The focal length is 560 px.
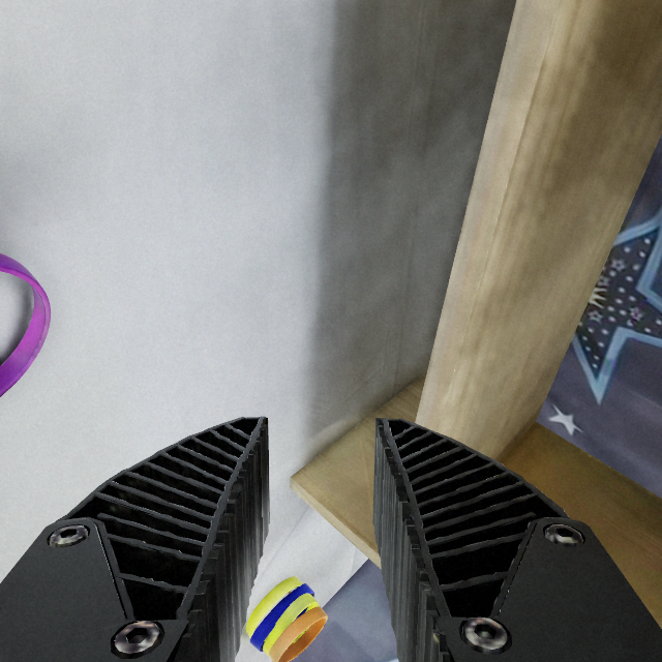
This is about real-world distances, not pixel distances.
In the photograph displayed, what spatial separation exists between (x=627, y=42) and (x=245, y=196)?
17.3 cm

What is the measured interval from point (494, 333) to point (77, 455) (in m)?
0.211

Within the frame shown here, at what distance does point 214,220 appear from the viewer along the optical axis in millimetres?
254

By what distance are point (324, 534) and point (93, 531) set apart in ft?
1.638

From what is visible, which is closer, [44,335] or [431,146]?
[44,335]

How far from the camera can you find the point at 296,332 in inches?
13.58

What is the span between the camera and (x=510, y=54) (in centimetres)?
18.8

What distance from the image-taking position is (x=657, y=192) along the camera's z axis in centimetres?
36.6

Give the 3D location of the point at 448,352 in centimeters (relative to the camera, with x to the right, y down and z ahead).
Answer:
(5.5, 1.0, 26.4)

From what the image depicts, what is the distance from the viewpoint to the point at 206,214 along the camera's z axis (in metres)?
0.248

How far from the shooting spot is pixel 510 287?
0.268 meters

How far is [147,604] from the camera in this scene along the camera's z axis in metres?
0.072

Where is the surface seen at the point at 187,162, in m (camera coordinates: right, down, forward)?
(-0.058, -0.069, 0.228)

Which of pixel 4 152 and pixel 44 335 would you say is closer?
pixel 4 152

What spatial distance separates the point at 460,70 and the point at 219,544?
0.335m

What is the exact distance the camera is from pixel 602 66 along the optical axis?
0.727 feet

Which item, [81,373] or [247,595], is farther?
[81,373]
